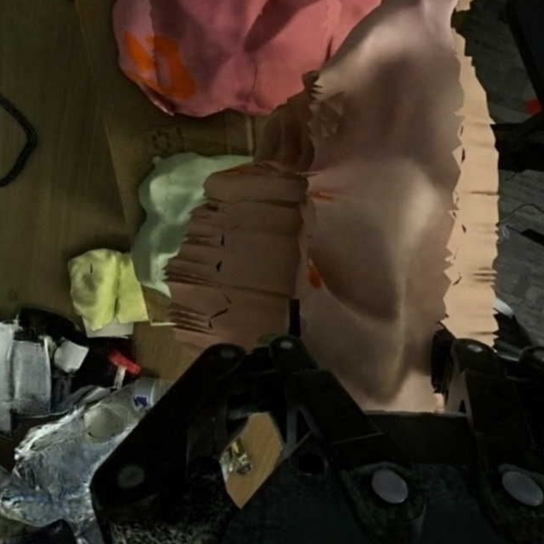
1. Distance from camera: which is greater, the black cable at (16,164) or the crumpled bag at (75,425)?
The crumpled bag
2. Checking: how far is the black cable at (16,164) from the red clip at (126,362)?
439 mm
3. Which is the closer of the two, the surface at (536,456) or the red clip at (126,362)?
The surface at (536,456)
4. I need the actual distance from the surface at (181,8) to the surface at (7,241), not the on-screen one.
649 mm
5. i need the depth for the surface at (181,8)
329 mm
